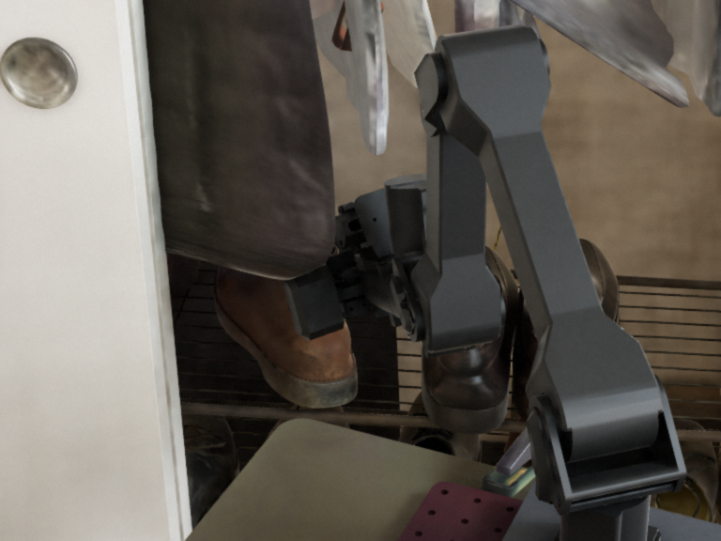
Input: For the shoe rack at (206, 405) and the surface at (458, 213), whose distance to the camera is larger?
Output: The shoe rack at (206, 405)
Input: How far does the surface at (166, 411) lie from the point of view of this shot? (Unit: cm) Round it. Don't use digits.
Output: One hundred fifty-eight centimetres
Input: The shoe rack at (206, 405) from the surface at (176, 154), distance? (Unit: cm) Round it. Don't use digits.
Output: Thirty-five centimetres
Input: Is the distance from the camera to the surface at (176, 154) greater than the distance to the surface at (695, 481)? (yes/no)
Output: No
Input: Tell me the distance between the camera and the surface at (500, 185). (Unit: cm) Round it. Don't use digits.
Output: One hundred fifteen centimetres
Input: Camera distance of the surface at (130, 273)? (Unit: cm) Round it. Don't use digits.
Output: One hundred forty-seven centimetres
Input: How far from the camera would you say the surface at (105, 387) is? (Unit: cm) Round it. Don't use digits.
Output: One hundred fifty-four centimetres
